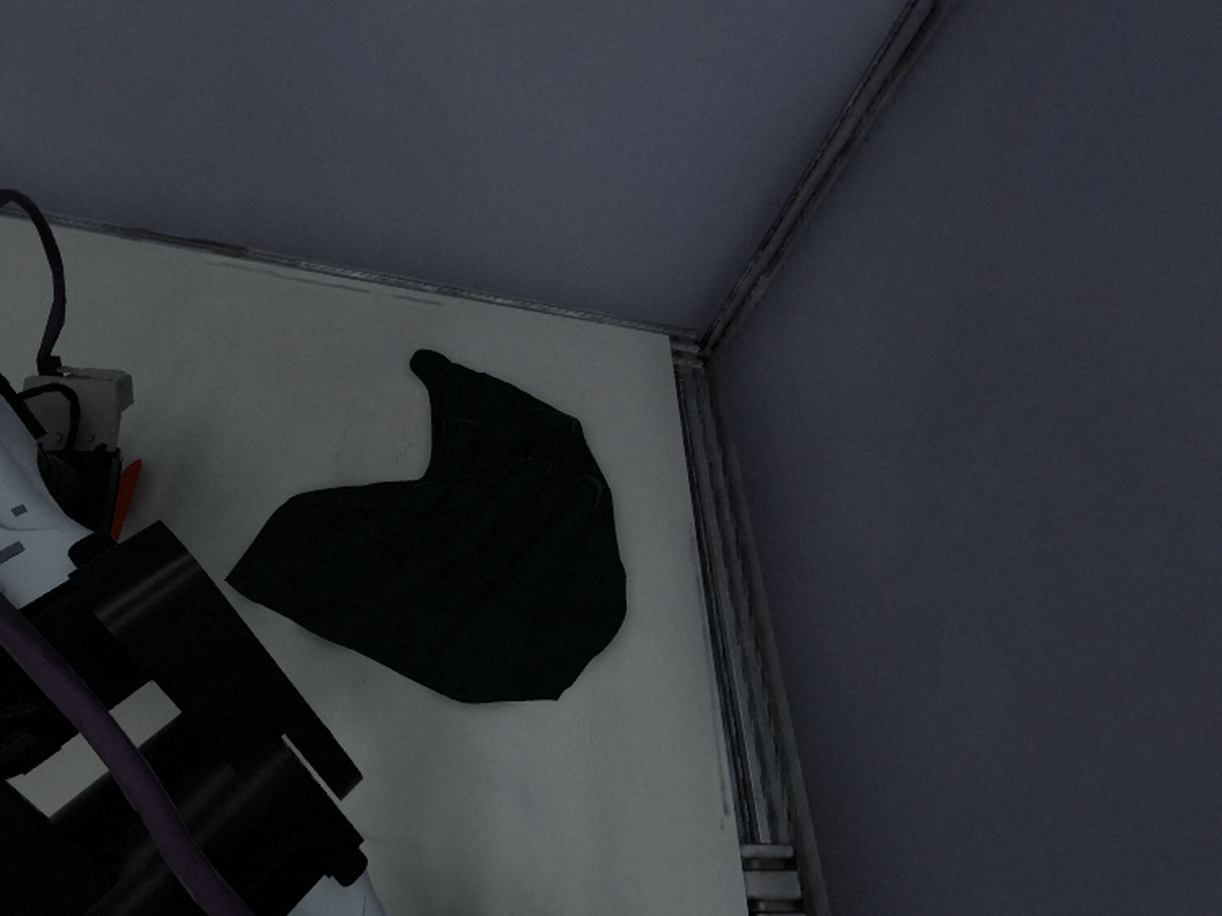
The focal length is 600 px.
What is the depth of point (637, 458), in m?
0.73
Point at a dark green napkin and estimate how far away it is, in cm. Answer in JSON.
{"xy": [510, 472], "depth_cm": 63.5}
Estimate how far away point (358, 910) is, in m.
0.22
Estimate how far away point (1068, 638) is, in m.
0.39
